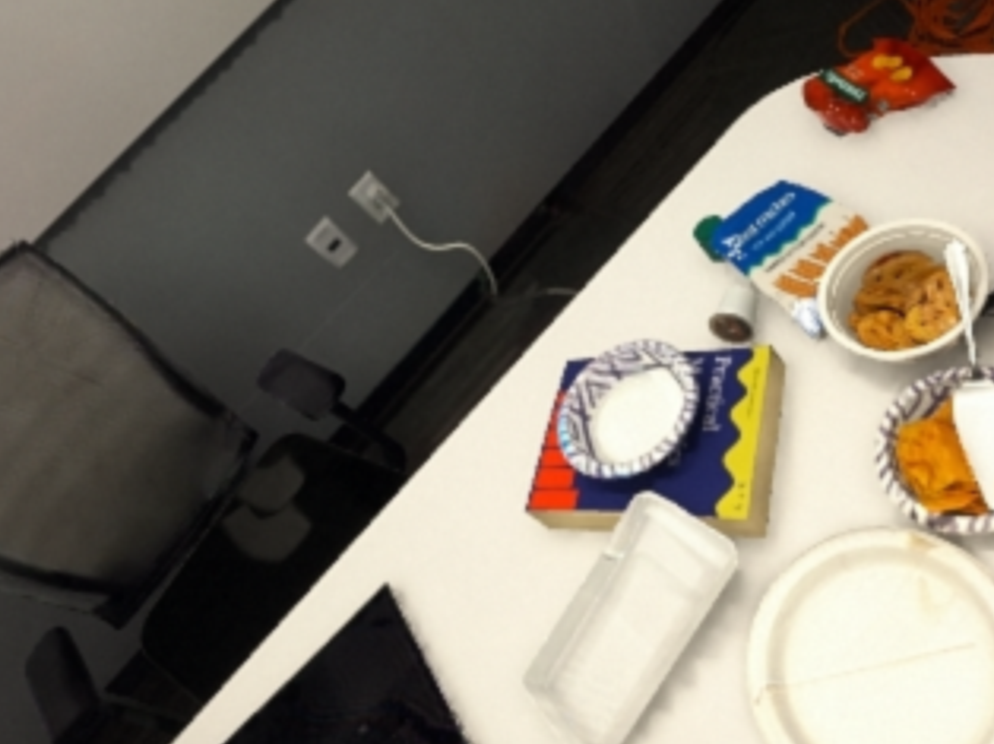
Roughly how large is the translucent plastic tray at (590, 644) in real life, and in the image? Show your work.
True size ≈ 22.8 cm
Edge pixels: (554, 734), (695, 516)
Apparent size = √((695 − 554)² + (734 − 516)²) = 260 px
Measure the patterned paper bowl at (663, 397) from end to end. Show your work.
True size ≈ 15.1 cm
Edge pixels: (572, 465), (683, 355)
Apparent size = √((683 − 572)² + (465 − 355)²) = 156 px
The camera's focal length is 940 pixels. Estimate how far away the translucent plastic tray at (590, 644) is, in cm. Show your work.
Depth = focal length × true size ÷ apparent size = 940 × 22.8 ÷ 260 = 82.4 cm
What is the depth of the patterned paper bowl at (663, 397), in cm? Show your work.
Depth = focal length × true size ÷ apparent size = 940 × 15.1 ÷ 156 = 91.0 cm
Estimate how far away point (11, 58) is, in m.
1.605
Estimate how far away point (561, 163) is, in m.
2.421
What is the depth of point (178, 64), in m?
1.768
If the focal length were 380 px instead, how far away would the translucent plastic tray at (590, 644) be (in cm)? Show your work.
Depth = focal length × true size ÷ apparent size = 380 × 22.8 ÷ 260 = 33.3 cm
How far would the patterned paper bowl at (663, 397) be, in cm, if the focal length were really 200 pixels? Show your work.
Depth = focal length × true size ÷ apparent size = 200 × 15.1 ÷ 156 = 19.4 cm
